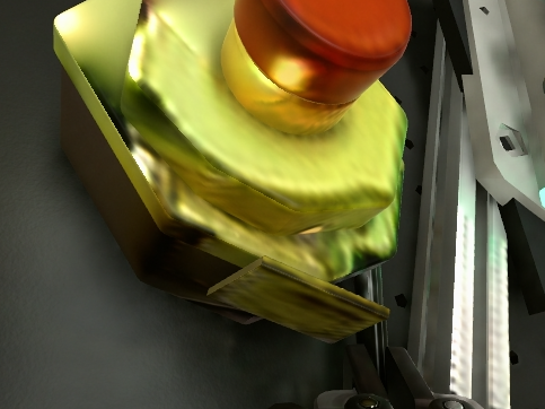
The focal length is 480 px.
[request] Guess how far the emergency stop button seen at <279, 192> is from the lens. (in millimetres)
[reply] That's 113 millimetres.
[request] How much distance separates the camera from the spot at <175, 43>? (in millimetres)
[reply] It's roughly 120 millimetres from the lens.
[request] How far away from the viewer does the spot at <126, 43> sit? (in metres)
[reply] Roughly 0.134 metres.
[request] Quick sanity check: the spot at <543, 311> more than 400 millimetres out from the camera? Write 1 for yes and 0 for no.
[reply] 0
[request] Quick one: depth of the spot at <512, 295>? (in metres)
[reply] It's roughly 0.218 metres from the lens.
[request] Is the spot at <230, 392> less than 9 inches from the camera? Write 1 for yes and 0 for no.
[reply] 1
